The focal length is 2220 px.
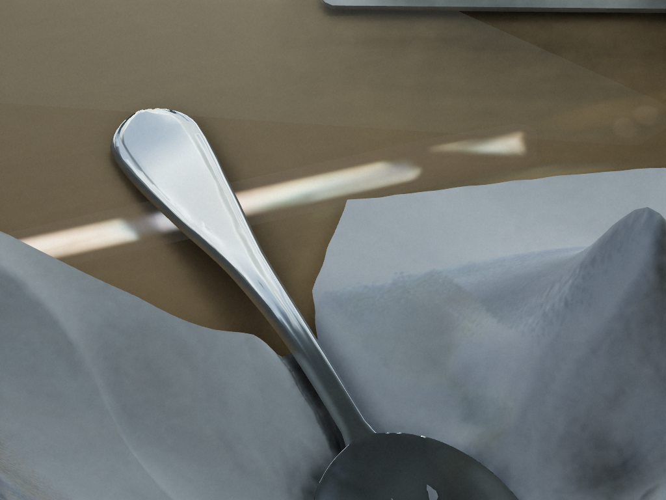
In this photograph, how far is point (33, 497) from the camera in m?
0.35

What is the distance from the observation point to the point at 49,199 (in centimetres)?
53.9

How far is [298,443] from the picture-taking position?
46.9cm

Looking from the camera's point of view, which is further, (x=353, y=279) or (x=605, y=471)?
(x=353, y=279)

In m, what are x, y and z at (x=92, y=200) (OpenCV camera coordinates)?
(-0.058, -0.012, 0.538)

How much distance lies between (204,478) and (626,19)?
20.1cm

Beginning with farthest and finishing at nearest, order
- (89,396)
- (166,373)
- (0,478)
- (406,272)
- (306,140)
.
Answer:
1. (306,140)
2. (406,272)
3. (166,373)
4. (89,396)
5. (0,478)

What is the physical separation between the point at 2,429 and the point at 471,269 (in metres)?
0.16

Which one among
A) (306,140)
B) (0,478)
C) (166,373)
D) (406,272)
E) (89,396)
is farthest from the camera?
(306,140)

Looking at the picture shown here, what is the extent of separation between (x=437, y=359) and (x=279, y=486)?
0.161ft

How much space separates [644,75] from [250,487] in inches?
6.83

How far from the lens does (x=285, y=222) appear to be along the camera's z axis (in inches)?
20.90

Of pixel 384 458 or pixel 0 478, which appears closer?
pixel 0 478

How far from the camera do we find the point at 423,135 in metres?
0.55

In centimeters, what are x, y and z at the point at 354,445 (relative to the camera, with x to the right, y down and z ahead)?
(0.5, 4.1, 47.0)

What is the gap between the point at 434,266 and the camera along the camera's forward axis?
503mm

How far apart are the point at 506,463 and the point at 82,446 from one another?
10.8 cm

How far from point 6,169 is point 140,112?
0.04 m

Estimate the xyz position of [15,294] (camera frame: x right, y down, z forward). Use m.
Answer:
(-0.058, 0.008, 0.406)

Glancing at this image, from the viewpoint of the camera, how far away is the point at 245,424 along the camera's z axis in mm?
461

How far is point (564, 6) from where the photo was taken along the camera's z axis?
578 mm

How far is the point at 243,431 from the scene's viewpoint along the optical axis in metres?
0.46

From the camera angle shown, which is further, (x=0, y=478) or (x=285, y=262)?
(x=285, y=262)
